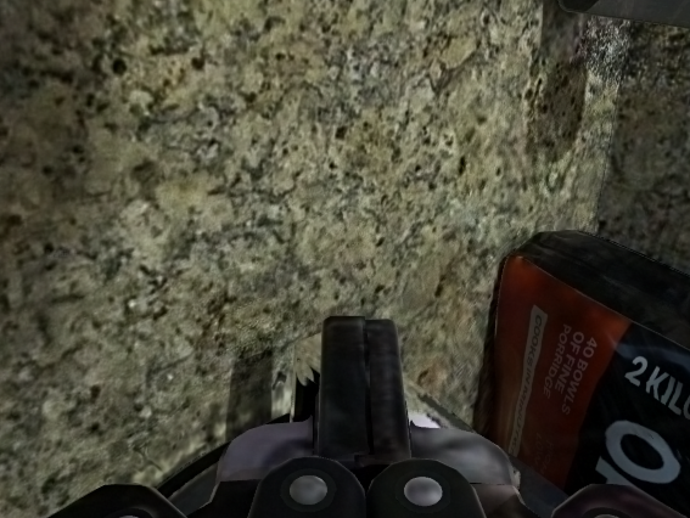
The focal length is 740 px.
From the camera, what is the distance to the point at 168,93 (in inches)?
12.51

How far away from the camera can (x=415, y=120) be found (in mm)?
432

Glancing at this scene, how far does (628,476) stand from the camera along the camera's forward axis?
19.81 inches

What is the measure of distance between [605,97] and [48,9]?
0.437 m

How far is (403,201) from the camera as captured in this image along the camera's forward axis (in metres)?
0.451

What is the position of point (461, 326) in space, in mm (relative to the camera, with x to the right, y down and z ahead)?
(86, 49, 546)

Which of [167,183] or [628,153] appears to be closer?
[167,183]

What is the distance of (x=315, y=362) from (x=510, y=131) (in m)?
0.243

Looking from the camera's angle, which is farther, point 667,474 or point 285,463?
point 667,474

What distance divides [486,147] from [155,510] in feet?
1.442

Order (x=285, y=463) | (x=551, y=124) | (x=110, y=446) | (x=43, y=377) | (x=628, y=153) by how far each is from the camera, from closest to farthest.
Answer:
1. (x=285, y=463)
2. (x=43, y=377)
3. (x=110, y=446)
4. (x=551, y=124)
5. (x=628, y=153)

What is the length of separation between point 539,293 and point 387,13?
234 millimetres

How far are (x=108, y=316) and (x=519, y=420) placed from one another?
353mm

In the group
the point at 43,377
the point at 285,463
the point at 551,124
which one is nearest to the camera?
the point at 285,463

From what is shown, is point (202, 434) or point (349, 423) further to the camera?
point (202, 434)

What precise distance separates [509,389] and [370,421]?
1.697 ft

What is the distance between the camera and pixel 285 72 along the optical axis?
1.168 feet

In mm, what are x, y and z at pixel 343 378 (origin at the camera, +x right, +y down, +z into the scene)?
(0, 16, 103)

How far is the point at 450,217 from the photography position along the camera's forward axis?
0.489 m

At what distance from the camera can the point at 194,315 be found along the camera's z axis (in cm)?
37.1

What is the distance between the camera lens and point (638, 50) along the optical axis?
0.562m

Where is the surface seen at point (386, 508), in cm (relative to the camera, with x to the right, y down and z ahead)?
(0.4, 2.5, 7.7)

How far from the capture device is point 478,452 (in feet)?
0.306
